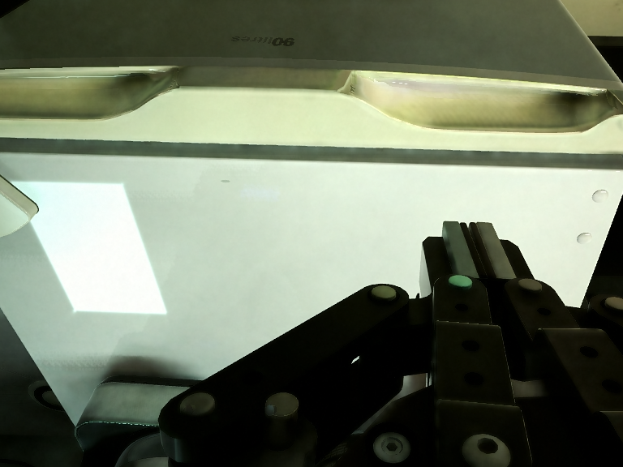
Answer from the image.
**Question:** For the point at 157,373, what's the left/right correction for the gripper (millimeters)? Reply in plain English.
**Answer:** Just about 236 mm to the left.

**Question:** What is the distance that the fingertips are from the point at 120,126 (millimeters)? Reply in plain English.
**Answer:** Around 266 mm to the point at 120,126.

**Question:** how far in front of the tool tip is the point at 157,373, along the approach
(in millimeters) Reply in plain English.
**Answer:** Something like 250 mm.

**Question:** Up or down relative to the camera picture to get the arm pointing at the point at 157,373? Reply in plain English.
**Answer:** It has to go down to point at the point at 157,373.

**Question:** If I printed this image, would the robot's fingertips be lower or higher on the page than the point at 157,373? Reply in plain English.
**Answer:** The robot's fingertips are higher in the image.

